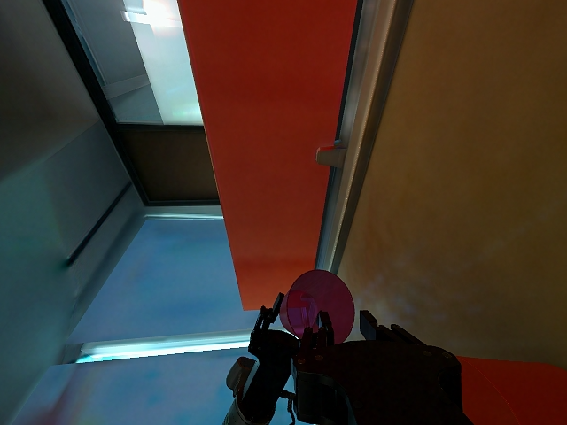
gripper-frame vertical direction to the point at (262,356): down
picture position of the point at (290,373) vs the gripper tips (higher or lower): lower
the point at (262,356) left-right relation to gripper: left
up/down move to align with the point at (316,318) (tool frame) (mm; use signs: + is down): 46
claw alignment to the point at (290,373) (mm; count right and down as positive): (-45, 111)
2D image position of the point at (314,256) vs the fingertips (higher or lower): higher
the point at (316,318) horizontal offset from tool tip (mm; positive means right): -10
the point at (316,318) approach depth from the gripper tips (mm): 110
